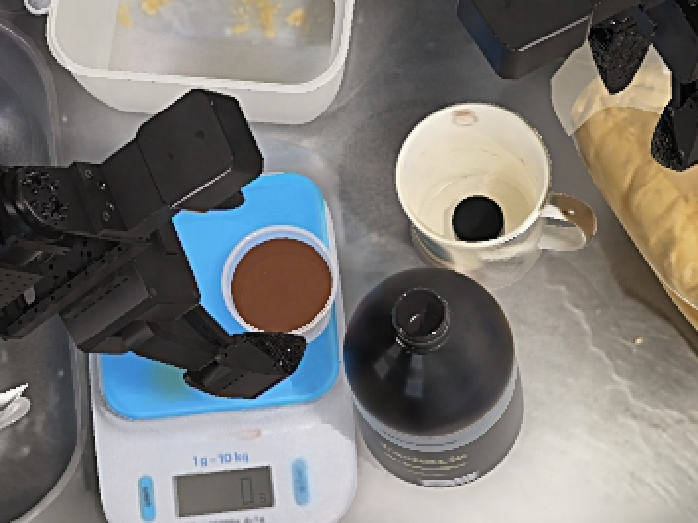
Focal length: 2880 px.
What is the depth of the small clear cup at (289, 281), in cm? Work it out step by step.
Real size ~ 6.6 cm
Endpoints: (223, 267), (336, 292)
Size in pixels = sqrt((336 - 223)**2 + (292 - 267)**2) = 116 px
Depth = focal length * real size / size in pixels = 2880 * 6.6 / 116 = 163.9 cm
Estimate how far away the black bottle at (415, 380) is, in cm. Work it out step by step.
Real size ~ 8.9 cm
Endpoints: (351, 393), (516, 361)
Size in pixels = sqrt((516 - 351)**2 + (393 - 361)**2) = 168 px
Depth = focal length * real size / size in pixels = 2880 * 8.9 / 168 = 152.6 cm
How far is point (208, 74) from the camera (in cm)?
173.9
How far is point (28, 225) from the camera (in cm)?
135.0
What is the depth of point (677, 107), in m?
1.388
